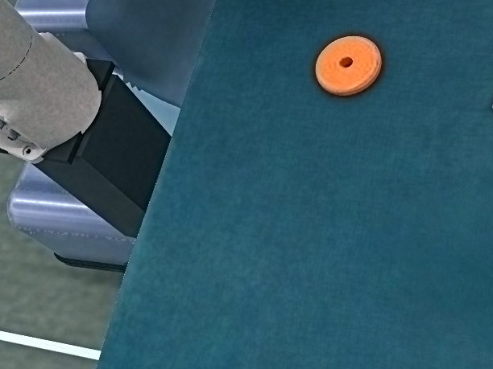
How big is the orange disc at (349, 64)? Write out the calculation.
Real span ≈ 8.7 cm
Edges: (318, 80), (378, 50)
Apparent span = √((378 − 318)² + (80 − 50)²) = 67 px
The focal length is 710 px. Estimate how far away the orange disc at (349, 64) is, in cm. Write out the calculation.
Distance from the camera = focal length × real span ÷ apparent span = 710 × 8.7 ÷ 67 = 92.2 cm
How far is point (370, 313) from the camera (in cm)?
81.0
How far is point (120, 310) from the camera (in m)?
0.904
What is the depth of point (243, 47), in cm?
100.9
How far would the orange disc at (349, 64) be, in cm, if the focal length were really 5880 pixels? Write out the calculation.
Distance from the camera = focal length × real span ÷ apparent span = 5880 × 8.7 ÷ 67 = 763.5 cm
